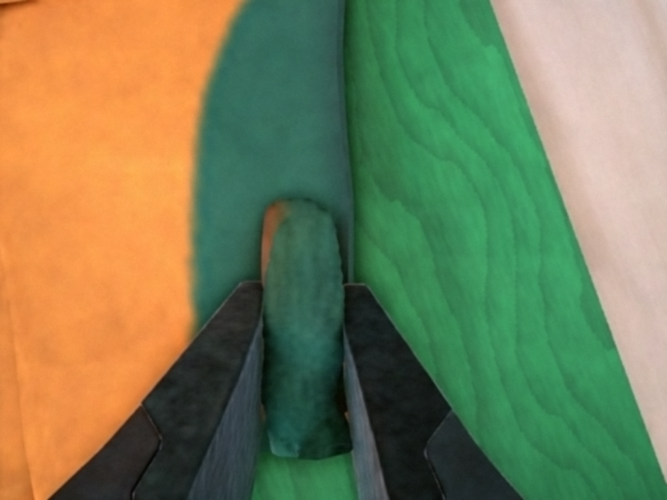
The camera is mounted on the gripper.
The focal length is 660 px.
From the lens, the spot at (399,75) is about 5.1 in away.
Between the spot at (298,260) and the spot at (399,75), the distance is 1.9 in.
The depth at the spot at (298,260) is 4.0 in.
The distance separating the spot at (43,83) and the spot at (252,265) is roughly 2.0 in.
A straight line from the spot at (144,388) to the spot at (99,105) would be 2.0 in long.
